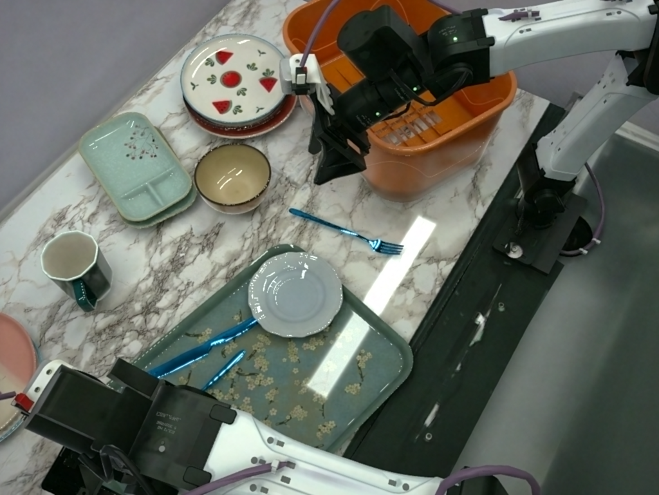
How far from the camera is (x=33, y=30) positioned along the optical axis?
0.984m

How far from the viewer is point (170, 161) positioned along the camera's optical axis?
43.47 inches

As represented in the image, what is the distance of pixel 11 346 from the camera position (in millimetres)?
942

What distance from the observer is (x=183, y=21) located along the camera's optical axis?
50.32 inches

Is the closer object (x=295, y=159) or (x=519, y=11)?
(x=519, y=11)

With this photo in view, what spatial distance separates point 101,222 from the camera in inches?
42.55

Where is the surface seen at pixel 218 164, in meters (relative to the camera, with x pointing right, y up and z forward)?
(-0.197, 0.146, 1.098)

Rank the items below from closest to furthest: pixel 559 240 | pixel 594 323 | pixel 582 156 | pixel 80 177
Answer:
1. pixel 582 156
2. pixel 594 323
3. pixel 559 240
4. pixel 80 177

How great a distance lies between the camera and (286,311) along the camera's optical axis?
38.44 inches

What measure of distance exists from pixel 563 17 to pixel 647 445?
1.975 ft

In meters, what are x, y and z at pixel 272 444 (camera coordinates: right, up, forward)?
(-0.042, -0.145, 0.456)

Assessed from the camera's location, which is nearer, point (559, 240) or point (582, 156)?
point (582, 156)

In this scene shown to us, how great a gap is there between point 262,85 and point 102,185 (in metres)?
0.354

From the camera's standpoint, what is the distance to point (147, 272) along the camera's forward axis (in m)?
1.031

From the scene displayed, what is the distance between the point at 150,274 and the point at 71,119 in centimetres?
35.0

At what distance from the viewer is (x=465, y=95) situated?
1.146 metres

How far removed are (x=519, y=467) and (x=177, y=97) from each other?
90.0 centimetres
